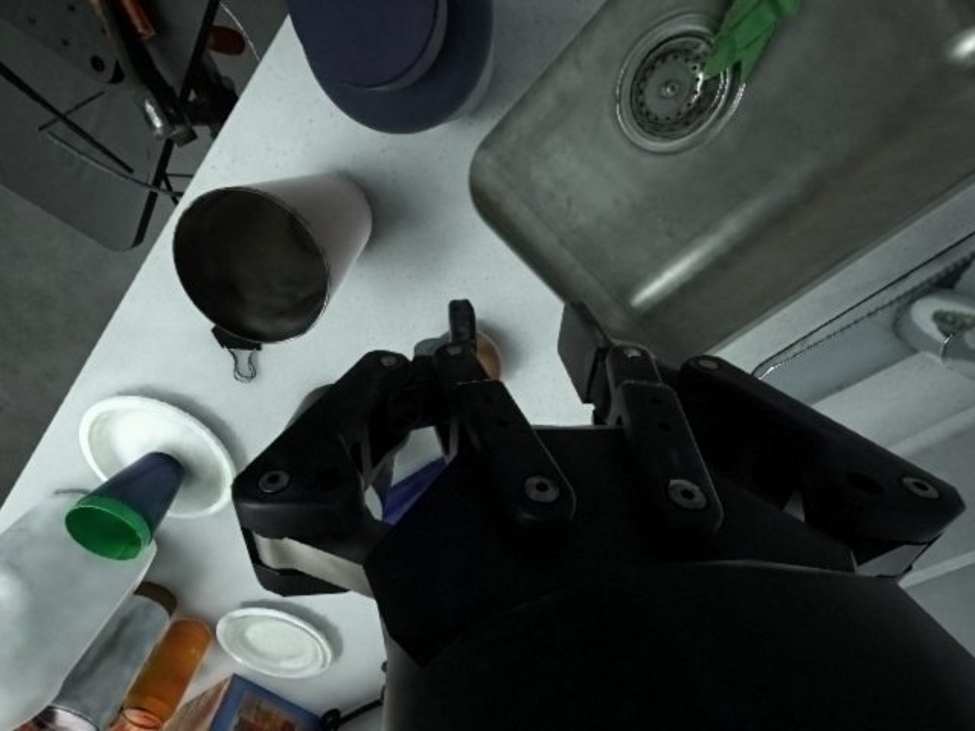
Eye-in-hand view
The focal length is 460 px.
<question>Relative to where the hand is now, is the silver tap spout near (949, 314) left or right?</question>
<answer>Right!</answer>
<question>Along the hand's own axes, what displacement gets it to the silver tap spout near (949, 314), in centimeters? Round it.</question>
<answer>The fingertips will meet the silver tap spout near (949, 314) after a gripper-frame move of 32 cm to the right, 6 cm down and 13 cm forward.</answer>
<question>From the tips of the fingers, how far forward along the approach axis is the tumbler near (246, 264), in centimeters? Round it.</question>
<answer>Approx. 15 cm.</answer>
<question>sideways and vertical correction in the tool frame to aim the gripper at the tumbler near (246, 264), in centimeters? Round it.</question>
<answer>You'd move 16 cm to the left and 3 cm down.</answer>
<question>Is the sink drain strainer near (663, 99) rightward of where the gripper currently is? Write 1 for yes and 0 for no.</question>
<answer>1</answer>
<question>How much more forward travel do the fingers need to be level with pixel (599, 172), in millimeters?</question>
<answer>Pixel (599, 172) is 351 mm ahead.</answer>
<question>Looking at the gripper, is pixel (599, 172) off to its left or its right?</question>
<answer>The answer is right.</answer>
